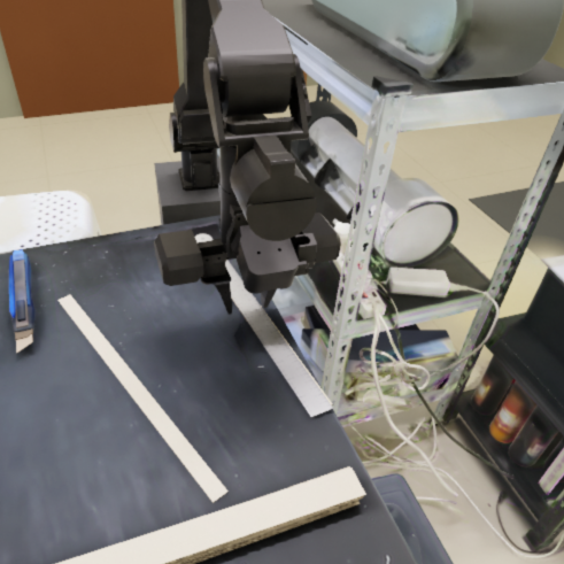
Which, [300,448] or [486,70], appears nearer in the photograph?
[300,448]

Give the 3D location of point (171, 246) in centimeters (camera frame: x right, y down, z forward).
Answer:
(-10.8, -3.5, 50.9)

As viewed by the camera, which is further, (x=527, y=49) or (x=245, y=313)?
(x=527, y=49)

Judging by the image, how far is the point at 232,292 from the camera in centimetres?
64.8

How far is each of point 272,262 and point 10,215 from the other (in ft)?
2.852

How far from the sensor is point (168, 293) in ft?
2.116

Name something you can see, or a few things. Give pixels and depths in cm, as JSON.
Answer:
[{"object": "cardboard strip", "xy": [163, 546], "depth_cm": 39.5}, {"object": "silver metal ruler", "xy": [307, 395], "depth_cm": 53.4}, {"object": "narrow beige cardboard offcut", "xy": [160, 424], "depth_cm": 49.8}]

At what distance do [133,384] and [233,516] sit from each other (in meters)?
0.183

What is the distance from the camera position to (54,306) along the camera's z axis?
0.616 meters

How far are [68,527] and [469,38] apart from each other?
754mm

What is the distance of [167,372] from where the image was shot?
549 mm

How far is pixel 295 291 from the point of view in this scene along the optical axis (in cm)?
151.6

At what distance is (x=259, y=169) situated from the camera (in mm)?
407

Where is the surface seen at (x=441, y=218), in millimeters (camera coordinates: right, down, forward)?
(346, -137, 1163)

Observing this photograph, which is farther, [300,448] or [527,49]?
[527,49]

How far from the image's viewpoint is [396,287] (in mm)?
1167

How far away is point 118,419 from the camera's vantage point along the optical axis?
1.643ft

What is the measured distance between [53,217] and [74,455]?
76.6cm
